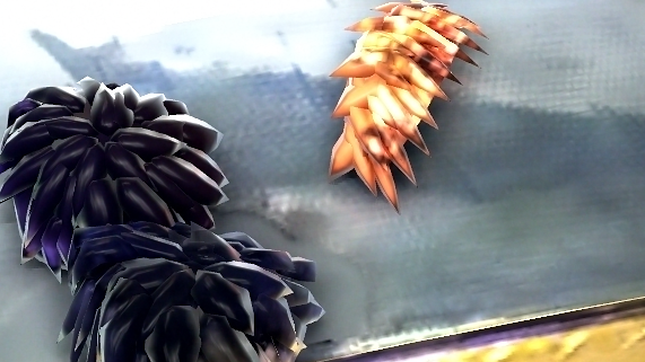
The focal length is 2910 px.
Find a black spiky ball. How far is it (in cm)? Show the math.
Location: (235, 307)
Edge pixels: (65, 318), (301, 348)
Size in the image = √((301 - 65)² + (348 - 318)²) = 238 px
Actual size ≈ 5.9 cm
Distance from the camera = focal length · actual size / size in the image = 2910 · 5.9 / 238 = 72.1 cm
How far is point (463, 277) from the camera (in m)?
0.76
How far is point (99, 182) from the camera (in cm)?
73.9
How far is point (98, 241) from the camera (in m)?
0.72
